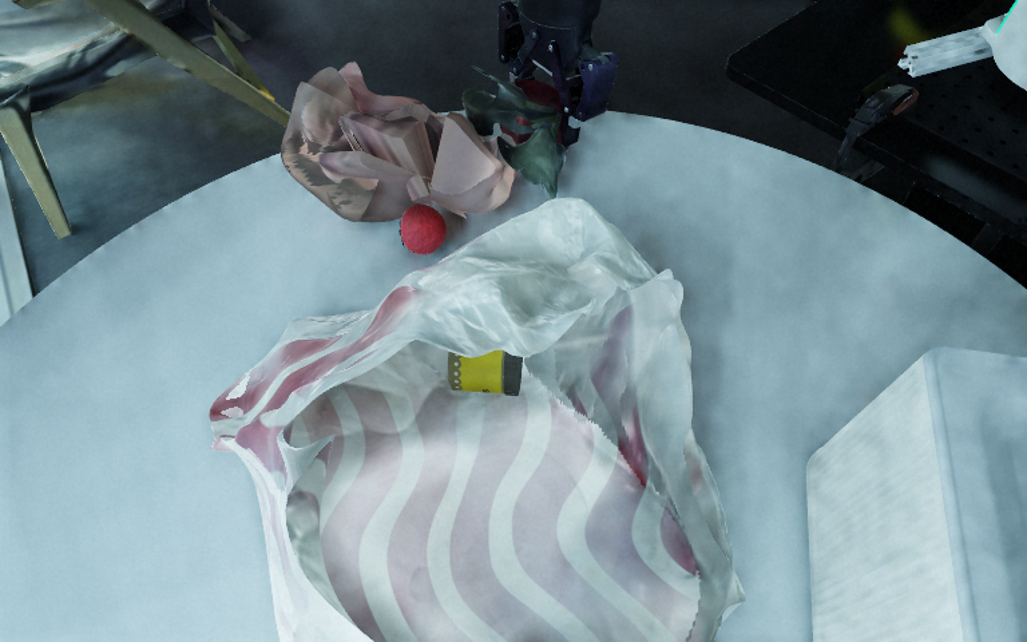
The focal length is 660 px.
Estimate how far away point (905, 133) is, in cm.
68.7
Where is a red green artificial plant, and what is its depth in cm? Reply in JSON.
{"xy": [519, 102], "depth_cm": 63.3}
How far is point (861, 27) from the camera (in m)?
0.80
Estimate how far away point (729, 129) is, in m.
1.82
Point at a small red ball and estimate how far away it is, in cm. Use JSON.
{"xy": [421, 228], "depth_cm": 58.7}
